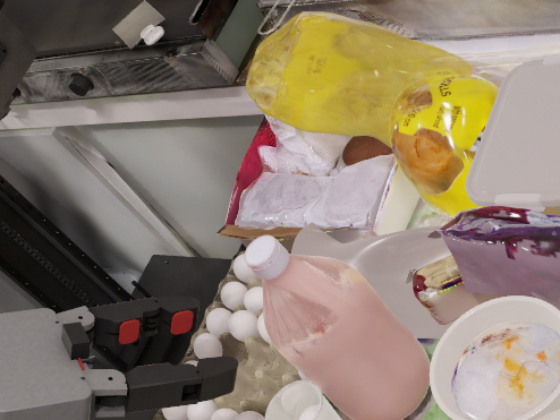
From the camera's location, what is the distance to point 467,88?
4.920ft

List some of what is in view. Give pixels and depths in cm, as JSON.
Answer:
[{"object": "big pink sauce bottle", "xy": [371, 387], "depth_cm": 132.2}]

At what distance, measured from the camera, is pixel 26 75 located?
6.734ft

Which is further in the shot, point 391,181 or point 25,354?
point 391,181

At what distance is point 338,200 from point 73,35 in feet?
2.27

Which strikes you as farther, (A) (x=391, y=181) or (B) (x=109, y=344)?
(A) (x=391, y=181)

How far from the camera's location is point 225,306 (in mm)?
1659

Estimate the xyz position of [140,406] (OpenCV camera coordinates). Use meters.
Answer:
(-0.163, 0.229, 1.273)

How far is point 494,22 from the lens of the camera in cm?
153.3

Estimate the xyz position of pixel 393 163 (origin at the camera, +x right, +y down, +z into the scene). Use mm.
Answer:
(162, -66, 1580)

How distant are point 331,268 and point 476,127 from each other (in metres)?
0.34

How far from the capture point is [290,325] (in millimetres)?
1262

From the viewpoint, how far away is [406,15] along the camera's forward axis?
160.6cm

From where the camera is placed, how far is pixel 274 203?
1.68 m

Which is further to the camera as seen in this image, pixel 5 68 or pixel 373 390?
pixel 5 68

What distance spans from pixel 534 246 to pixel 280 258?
12.28 inches

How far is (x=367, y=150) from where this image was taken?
1.66 meters

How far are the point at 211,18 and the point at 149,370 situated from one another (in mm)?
692
